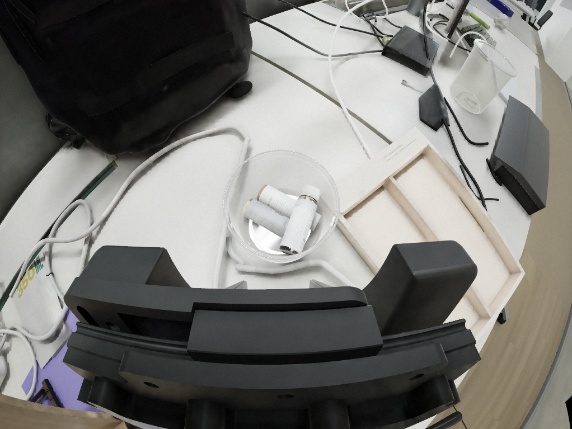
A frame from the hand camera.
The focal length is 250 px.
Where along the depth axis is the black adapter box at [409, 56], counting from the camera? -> around 42.3 cm
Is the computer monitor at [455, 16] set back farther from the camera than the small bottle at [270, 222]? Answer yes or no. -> yes
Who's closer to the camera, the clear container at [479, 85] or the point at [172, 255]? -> the point at [172, 255]
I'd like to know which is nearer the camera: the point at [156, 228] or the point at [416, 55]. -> the point at [156, 228]
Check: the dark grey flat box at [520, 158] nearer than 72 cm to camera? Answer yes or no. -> yes
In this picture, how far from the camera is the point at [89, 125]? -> around 28.3 cm
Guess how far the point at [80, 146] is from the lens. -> around 34.0 cm
